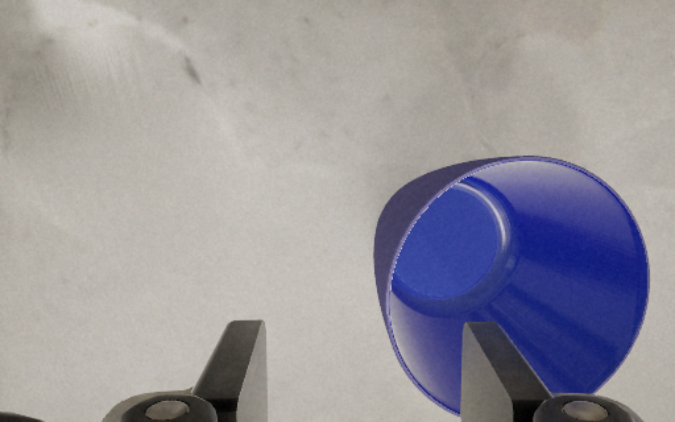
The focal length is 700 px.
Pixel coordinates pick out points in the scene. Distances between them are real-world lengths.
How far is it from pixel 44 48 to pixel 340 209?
0.12 m

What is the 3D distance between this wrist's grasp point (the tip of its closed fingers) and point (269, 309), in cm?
13.7

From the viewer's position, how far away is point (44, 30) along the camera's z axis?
0.24 meters

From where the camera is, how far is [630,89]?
273 mm

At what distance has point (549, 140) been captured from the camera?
0.27 metres

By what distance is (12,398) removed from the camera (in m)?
0.26

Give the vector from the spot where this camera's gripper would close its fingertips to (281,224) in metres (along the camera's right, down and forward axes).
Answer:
(-0.026, -0.025, 0.128)

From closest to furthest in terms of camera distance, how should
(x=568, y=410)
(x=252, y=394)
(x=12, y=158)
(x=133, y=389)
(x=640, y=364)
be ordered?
(x=568, y=410) < (x=252, y=394) < (x=12, y=158) < (x=133, y=389) < (x=640, y=364)

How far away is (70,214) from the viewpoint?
248mm

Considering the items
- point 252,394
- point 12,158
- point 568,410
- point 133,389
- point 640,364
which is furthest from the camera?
point 640,364

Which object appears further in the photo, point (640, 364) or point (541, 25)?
point (640, 364)

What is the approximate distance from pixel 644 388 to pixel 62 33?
268 mm

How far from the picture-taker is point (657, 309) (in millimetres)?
291

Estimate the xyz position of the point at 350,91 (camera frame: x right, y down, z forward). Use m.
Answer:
(0.005, -0.044, 0.256)

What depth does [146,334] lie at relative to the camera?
0.26 m

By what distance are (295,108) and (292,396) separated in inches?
4.36

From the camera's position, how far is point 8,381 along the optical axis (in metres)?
0.25

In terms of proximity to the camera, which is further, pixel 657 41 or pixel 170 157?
pixel 657 41

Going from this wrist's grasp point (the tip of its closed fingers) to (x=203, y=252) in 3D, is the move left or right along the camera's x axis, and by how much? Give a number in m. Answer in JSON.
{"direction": "left", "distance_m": 0.054}

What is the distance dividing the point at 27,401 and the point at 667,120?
268 millimetres

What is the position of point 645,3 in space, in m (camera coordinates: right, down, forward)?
(0.118, -0.080, 0.268)

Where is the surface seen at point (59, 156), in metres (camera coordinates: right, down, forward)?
(-0.097, -0.019, 0.244)

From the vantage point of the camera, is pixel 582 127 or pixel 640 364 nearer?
pixel 582 127

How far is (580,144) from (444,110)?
5.7 cm

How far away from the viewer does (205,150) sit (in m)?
0.25

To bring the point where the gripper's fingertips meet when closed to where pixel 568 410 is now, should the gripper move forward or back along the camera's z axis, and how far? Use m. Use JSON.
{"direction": "back", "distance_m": 0.047}

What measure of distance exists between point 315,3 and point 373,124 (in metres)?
0.05
